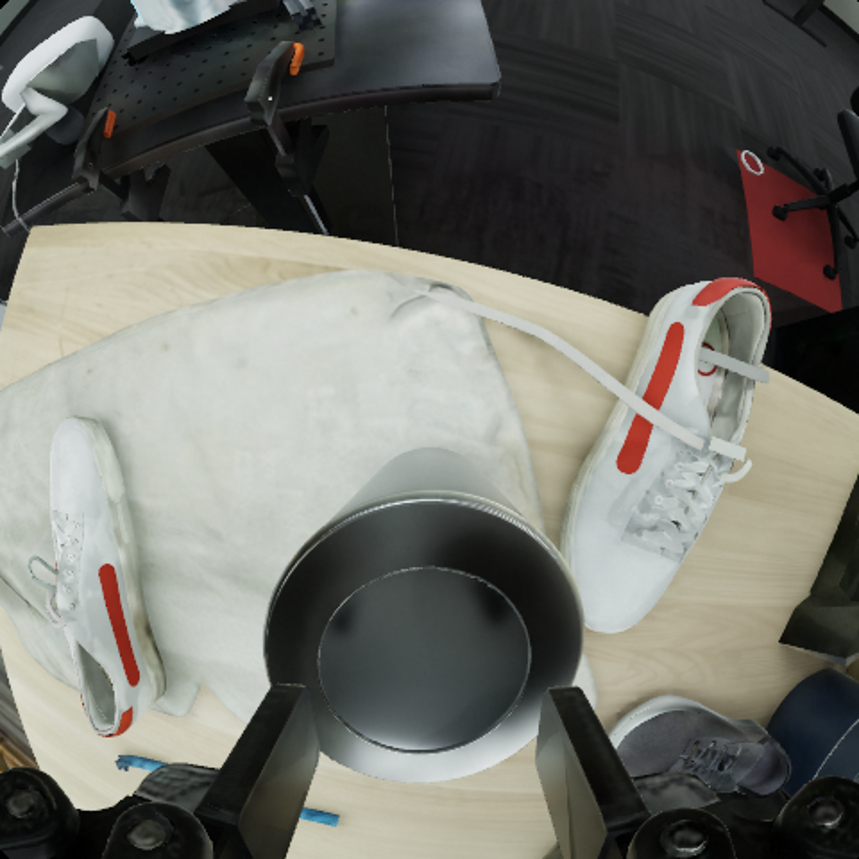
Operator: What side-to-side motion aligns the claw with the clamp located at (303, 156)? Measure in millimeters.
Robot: 128 to the left
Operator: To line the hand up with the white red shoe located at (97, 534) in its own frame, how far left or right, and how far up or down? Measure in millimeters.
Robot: 224 to the left; 11 down
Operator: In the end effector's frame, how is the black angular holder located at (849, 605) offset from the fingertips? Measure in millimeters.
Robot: 373 to the right; 97 down; 144 forward
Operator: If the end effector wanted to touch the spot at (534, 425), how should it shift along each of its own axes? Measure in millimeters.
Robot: 65 to the right; 63 up; 185 forward
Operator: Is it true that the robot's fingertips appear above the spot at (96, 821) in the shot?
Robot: yes
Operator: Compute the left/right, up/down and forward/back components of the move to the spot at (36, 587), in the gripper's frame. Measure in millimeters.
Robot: 382 to the left; 93 down; 182 forward
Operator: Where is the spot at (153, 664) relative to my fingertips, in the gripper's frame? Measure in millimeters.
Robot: 218 to the left; 125 down; 170 forward
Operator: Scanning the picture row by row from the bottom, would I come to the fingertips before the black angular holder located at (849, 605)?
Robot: yes
